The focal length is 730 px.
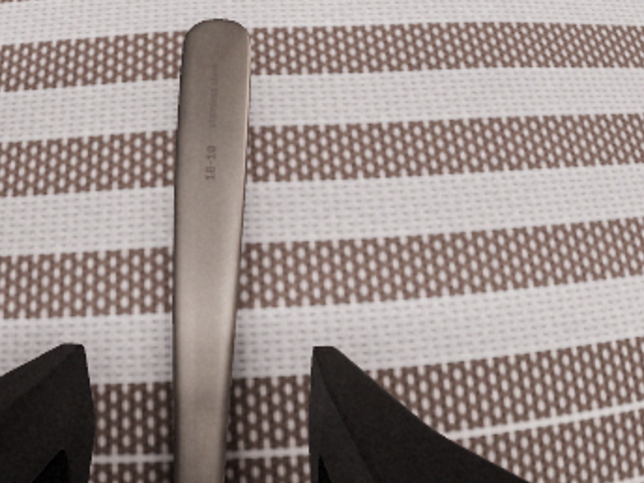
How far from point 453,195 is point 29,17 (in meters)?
0.091

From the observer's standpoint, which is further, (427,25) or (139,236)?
(427,25)

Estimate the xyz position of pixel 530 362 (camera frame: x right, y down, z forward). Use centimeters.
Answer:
(3.5, 2.1, 11.9)

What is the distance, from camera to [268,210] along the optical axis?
0.408 ft

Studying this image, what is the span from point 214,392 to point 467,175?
6.0 centimetres

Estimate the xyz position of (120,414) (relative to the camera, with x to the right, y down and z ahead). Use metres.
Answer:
(-0.031, 0.027, 0.110)

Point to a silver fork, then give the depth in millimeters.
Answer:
(214, 210), 119 millimeters

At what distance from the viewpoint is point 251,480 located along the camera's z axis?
10.8 centimetres

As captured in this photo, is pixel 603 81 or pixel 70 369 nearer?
pixel 70 369

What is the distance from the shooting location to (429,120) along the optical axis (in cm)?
13.5

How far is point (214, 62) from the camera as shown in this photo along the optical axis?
132mm

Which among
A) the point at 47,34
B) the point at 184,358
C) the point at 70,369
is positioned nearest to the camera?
the point at 70,369

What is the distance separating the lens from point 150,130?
0.128 metres

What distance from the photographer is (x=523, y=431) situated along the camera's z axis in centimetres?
11.5

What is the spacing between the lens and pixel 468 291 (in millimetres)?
123

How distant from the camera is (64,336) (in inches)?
4.46

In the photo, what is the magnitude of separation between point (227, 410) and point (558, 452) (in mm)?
54

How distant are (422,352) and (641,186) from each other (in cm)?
5.6
